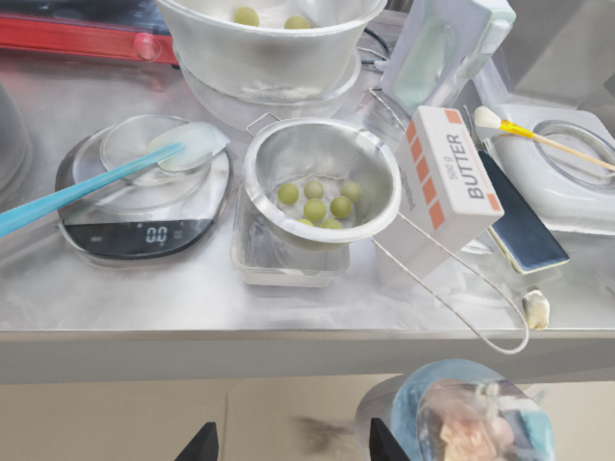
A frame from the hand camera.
Looking through the camera, the filling ball at (287, 197) is about 26.7 centimetres away.
Of the small metal container at (306, 142) and the spatula at (170, 146), the manipulator's fingertips sit nearer to the small metal container.
The point at (308, 128) lies ahead of the gripper tips, along the gripper axis, by 20.8 centimetres.
Along the gripper's pointing direction, the point at (123, 152) lies ahead of the fingertips by 26.7 centimetres.
